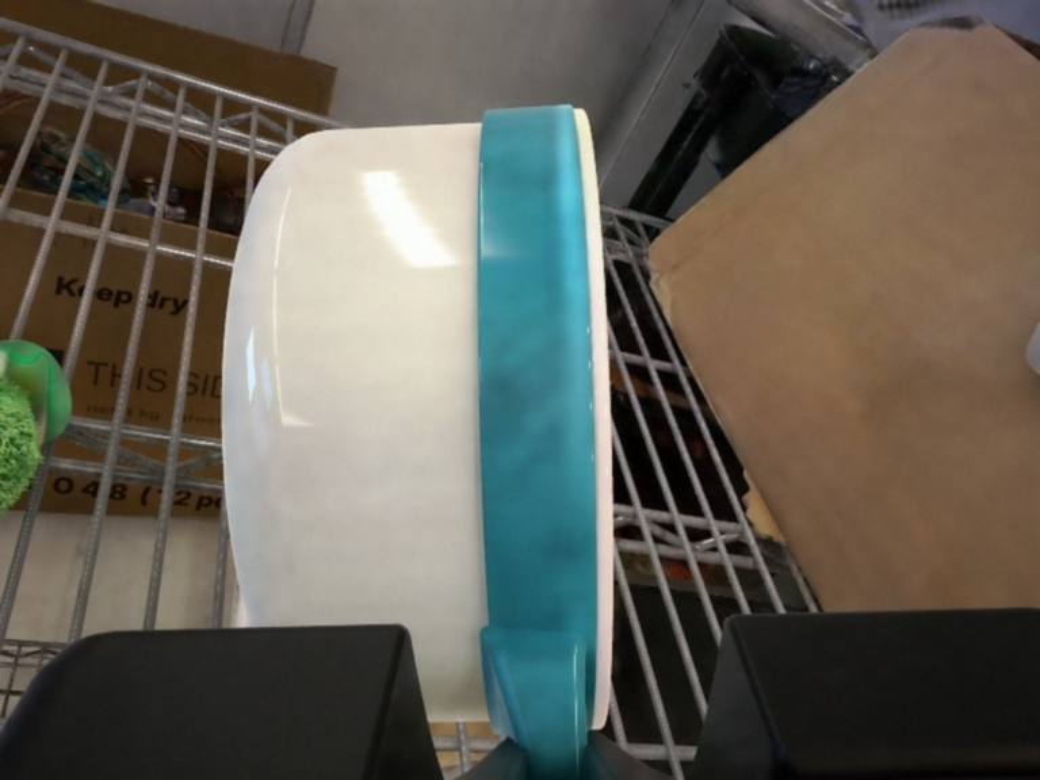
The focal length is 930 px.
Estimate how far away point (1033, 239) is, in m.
0.419
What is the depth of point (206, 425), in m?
1.097
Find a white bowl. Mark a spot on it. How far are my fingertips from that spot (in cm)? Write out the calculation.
Where the fingertips would meet: pixel (551, 752), depth ≈ 15.6 cm
White bowl: pixel (351, 363), depth ≈ 13.9 cm
Ahead = object depth - fingertip depth = 13.9 - 15.6 = -1.7 cm
Right of the fingertips ≈ -3.0 cm
Down from the fingertips ≈ -6.5 cm
Total distance = sqrt(ahead^2 + right^2 + down^2) = sqrt((-1.7)^2 + (-3.0)^2 + (-6.5)^2) = 7.4 cm
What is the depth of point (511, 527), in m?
0.137
